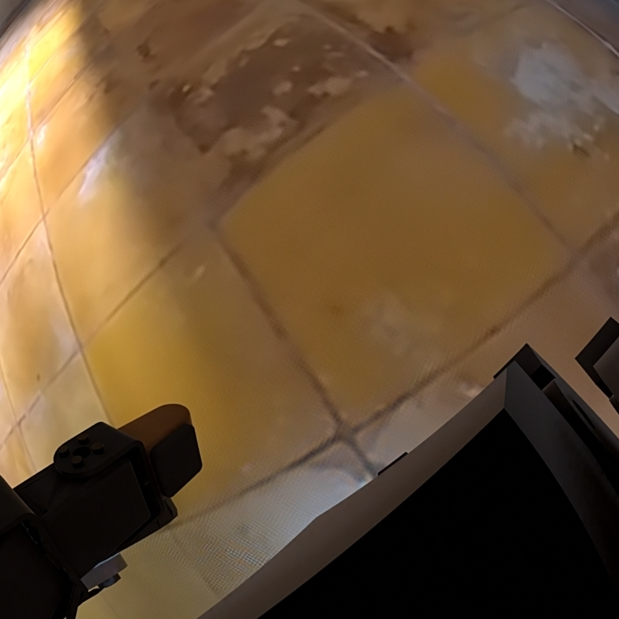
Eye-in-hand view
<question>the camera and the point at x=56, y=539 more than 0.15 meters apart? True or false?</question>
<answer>False</answer>
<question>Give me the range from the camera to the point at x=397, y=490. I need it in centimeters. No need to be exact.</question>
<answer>Approx. 2 centimeters</answer>
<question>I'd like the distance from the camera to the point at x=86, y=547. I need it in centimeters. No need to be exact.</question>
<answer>Approx. 7 centimeters</answer>
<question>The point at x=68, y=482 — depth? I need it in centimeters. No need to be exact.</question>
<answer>Approx. 8 centimeters</answer>
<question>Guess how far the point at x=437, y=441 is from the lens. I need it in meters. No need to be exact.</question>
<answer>Approx. 0.02 meters</answer>
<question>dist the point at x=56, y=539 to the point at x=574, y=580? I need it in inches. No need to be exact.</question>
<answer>Approx. 4 inches</answer>
